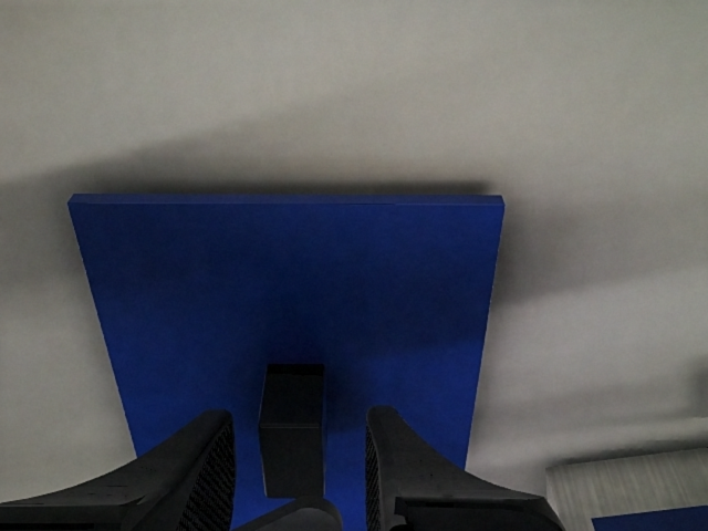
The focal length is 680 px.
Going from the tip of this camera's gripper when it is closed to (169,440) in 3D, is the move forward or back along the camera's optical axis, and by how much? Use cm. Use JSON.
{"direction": "back", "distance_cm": 2.7}

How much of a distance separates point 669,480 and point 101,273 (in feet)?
0.51

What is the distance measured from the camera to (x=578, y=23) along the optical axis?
12.5cm

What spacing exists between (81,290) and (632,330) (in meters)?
0.13

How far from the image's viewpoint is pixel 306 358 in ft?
0.53

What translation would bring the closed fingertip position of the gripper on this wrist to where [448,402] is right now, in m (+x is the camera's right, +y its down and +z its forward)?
(0.036, -0.010, 0.011)

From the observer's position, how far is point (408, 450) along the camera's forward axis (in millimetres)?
122

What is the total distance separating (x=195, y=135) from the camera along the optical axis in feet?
0.45

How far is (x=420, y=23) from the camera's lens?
0.12 metres

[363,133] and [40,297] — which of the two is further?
[40,297]

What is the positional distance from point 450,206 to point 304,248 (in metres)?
0.03

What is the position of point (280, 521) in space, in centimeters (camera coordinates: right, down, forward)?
(-0.8, 2.8, 7.3)

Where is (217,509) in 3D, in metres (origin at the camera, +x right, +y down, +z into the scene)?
(-0.028, 0.050, 0.138)

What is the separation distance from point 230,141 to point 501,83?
0.06m

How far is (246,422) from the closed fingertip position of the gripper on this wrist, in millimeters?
22

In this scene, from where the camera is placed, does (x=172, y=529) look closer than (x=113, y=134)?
Yes

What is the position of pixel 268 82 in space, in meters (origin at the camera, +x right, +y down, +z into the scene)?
(-0.017, -0.035, 0.131)

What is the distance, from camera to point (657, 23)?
0.410ft

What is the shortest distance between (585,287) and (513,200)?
31mm

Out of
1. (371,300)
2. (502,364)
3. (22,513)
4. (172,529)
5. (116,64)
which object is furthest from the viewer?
(502,364)

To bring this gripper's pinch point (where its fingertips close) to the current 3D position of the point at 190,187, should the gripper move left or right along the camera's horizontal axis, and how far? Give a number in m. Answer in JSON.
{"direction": "left", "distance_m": 0.022}

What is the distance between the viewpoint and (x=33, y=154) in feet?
0.46

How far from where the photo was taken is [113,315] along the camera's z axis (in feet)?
0.50

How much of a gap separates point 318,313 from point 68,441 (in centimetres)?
9.1

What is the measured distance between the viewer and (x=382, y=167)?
0.466 feet

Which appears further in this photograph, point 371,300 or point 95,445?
point 95,445

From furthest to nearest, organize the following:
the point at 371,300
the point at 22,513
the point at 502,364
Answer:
the point at 502,364, the point at 371,300, the point at 22,513
